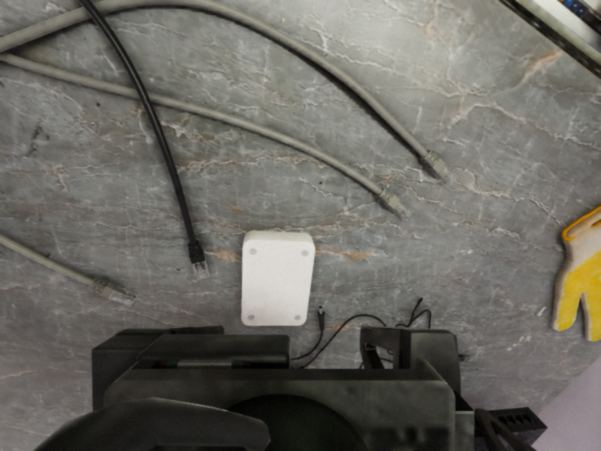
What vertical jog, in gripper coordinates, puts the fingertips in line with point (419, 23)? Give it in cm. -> Up: 23.5 centimeters.
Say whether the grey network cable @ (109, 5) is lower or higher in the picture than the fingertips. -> Higher.
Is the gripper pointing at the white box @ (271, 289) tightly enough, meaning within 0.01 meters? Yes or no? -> No.
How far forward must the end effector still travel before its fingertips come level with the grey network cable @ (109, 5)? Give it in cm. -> 1.1 centimeters.
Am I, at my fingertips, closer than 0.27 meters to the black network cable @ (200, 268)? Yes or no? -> Yes.
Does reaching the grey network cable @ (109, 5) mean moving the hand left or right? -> Left.
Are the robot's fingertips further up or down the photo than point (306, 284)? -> Down.
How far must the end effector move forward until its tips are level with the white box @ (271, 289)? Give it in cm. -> 8.9 centimeters.
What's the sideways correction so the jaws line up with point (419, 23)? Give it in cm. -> Right: 10.1 centimeters.
